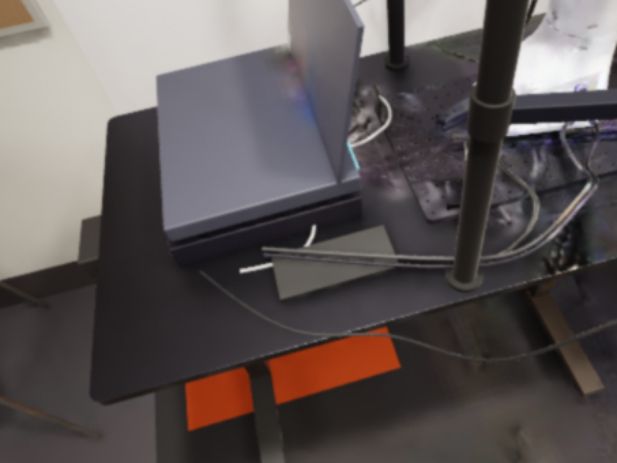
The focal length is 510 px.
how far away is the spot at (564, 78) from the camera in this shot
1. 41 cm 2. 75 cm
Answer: 2
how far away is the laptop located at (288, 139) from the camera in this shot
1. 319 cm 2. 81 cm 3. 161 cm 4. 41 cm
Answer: 2
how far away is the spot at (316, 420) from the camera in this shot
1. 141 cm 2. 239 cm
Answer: 1
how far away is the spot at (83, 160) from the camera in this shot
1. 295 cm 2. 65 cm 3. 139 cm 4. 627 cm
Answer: 3
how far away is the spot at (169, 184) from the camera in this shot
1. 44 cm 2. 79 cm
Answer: 2
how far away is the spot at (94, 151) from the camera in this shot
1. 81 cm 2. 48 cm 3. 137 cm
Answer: 3
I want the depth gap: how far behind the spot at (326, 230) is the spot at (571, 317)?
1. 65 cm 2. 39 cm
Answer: 1
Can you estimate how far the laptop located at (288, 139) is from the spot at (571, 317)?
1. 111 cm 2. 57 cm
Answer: 1
